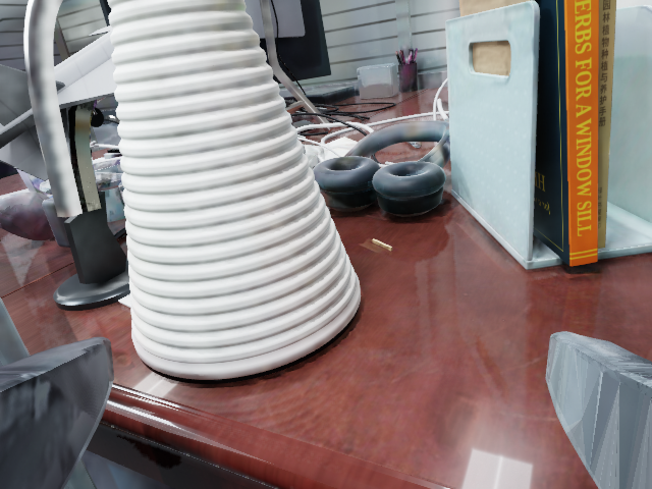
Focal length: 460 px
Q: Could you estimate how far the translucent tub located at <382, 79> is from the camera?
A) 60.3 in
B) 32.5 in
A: A) 60.3 in
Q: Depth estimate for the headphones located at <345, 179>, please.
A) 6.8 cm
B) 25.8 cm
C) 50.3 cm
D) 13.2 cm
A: C) 50.3 cm
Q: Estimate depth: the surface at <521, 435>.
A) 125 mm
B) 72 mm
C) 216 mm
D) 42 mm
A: C) 216 mm
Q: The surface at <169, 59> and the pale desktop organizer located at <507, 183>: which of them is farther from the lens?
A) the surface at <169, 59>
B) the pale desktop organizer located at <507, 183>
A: B) the pale desktop organizer located at <507, 183>
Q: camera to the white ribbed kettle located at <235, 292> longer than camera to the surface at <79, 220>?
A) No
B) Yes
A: A) No
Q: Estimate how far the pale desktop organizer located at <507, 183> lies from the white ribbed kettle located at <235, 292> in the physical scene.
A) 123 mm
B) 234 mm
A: B) 234 mm
